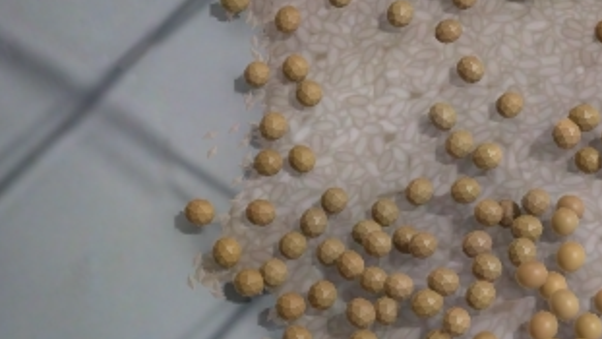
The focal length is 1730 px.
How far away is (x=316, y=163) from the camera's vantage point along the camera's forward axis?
370mm

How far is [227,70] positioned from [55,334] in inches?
2.76

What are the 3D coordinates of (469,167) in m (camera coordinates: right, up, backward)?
(0.035, 0.000, -0.362)

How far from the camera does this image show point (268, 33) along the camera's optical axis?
15.26 inches

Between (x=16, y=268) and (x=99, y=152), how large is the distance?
0.102 feet

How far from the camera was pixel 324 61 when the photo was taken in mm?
382

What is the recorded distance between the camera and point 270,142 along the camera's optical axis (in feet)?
1.226

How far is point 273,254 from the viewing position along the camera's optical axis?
1.181ft

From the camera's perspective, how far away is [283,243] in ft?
1.170

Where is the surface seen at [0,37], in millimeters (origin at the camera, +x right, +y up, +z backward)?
(-66, 29, -390)

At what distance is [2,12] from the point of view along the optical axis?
393 mm

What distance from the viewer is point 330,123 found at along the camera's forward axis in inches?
14.74

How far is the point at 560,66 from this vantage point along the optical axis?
0.367 meters

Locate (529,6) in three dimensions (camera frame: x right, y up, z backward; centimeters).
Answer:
(5.0, 3.6, -37.5)
